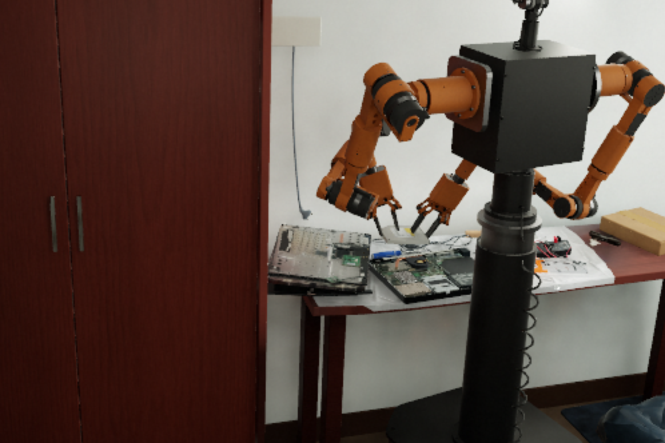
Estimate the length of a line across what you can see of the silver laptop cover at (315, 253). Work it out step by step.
Physical span ~ 27.3 cm
Opposite edges: (273, 249), (369, 260)
Span in the image = sqrt((369 - 273)**2 + (260 - 249)**2) = 97 px
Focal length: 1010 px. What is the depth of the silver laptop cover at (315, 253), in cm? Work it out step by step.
Depth = focal length * physical span / span in the image = 1010 * 27.3 / 97 = 284.3 cm
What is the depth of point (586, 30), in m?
3.242
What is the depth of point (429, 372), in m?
3.512
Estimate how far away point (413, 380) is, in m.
3.500
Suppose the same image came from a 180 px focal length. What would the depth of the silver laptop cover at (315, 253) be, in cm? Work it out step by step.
Depth = focal length * physical span / span in the image = 180 * 27.3 / 97 = 50.7 cm
